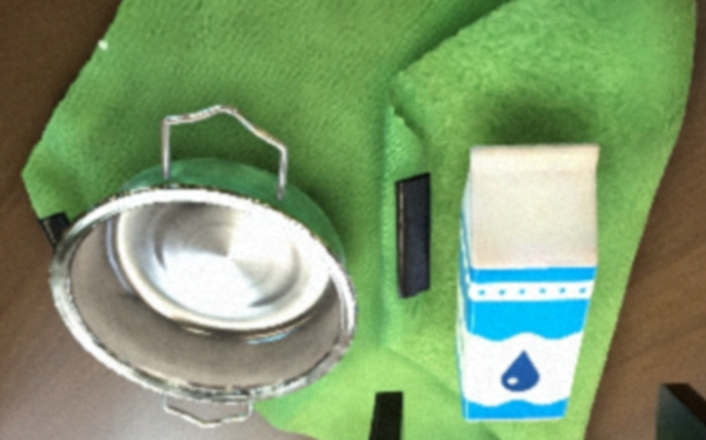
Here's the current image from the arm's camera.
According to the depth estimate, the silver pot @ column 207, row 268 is 9.3 inches from the camera.
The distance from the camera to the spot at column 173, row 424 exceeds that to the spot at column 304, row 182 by 3.7 inches.
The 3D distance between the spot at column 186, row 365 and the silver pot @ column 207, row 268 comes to 1.6 inches.
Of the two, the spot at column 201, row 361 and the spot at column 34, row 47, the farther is the spot at column 201, row 361.
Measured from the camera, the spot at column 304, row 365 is 9.0 inches away.
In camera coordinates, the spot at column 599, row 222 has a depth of 7.9 inches.
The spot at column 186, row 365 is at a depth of 9.5 inches.
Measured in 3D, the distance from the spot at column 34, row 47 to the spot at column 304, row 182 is 3.5 inches.
